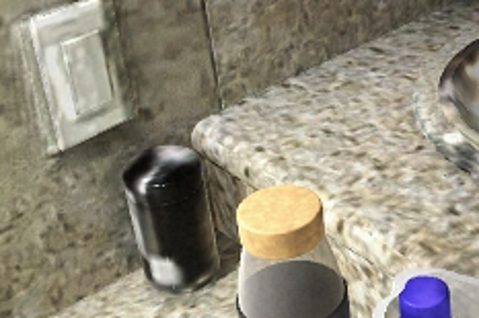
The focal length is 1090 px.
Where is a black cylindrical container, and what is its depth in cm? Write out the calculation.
Pixel: (188, 243)
Edge pixels: (156, 145), (189, 293)
Apparent size = sqrt((189 - 156)**2 + (293 - 145)**2) = 152 px
True size ~ 13.2 cm
Depth = focal length * true size / apparent size = 1090 * 13.2 / 152 = 94.7 cm
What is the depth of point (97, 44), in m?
0.87
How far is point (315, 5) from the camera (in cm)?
102.7
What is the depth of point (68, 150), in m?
0.90
